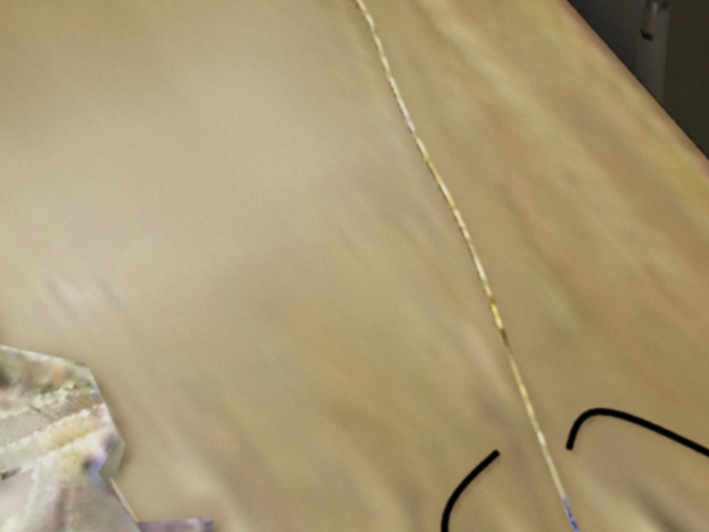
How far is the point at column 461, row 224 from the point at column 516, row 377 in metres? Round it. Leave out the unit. 0.1
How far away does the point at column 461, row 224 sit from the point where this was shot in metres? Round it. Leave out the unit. 1.8
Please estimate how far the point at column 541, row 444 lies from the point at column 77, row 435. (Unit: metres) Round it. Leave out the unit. 0.2
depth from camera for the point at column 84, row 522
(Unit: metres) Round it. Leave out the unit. 1.7
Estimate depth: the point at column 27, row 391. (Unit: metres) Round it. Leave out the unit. 1.8
